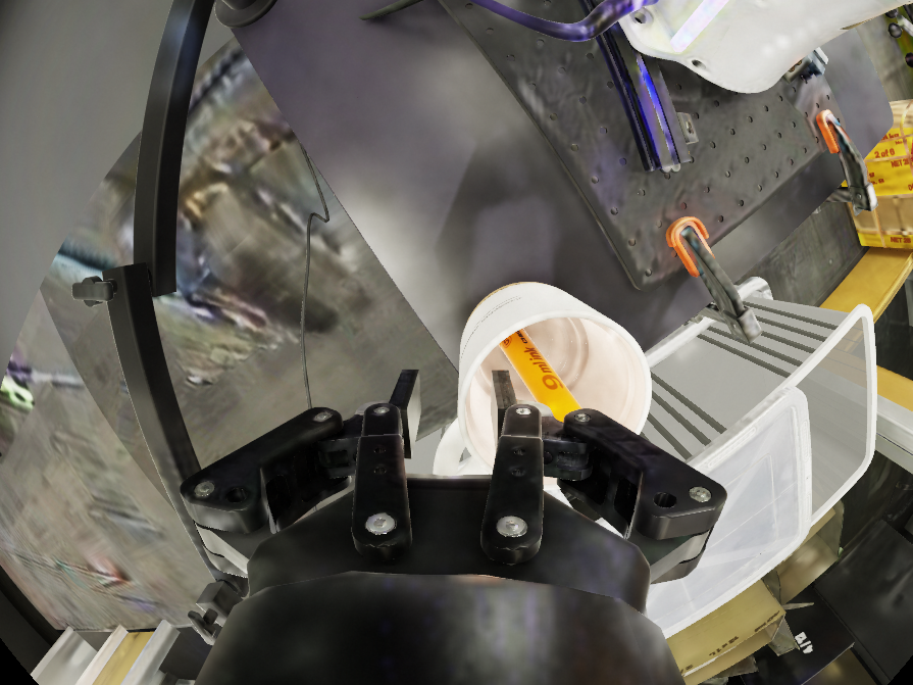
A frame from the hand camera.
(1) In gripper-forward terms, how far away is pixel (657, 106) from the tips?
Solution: 0.083 meters.
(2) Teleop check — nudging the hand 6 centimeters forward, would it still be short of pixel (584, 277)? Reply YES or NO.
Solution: YES.
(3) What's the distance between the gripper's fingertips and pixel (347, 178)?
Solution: 0.168 meters.
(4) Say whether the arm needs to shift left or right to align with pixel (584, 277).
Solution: Right.
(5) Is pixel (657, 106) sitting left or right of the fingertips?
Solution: Right.
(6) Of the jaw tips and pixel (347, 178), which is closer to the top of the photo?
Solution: Pixel (347, 178).
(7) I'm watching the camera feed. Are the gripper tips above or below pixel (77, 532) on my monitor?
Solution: Above.
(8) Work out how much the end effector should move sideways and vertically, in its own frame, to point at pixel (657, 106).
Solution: 0.132 meters to the right, 0.154 meters up.
